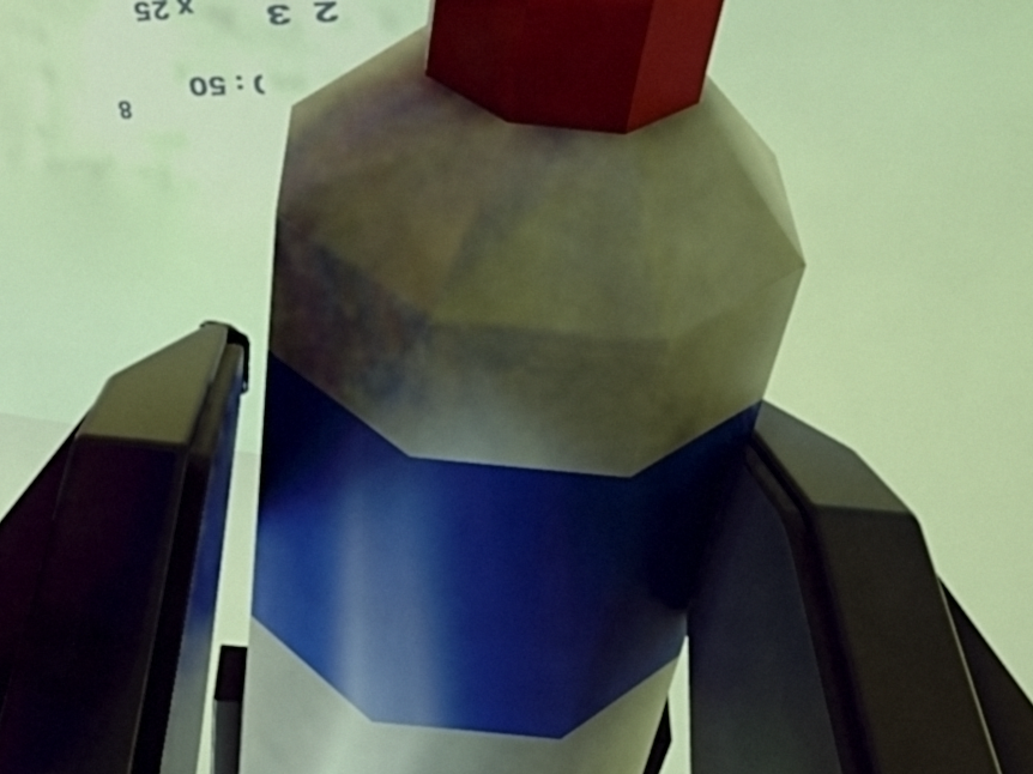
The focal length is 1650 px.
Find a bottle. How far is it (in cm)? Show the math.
Location: (435, 599)
Edges: (259, 478), (708, 536)
Size in pixels = √((708 - 259)² + (536 - 478)²) = 453 px
Physical size ≈ 3.0 cm
Distance = focal length × physical size / size in pixels = 1650 × 3.0 / 453 = 10.9 cm
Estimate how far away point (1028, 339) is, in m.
1.454
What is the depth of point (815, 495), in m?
0.096
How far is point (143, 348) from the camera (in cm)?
204.4
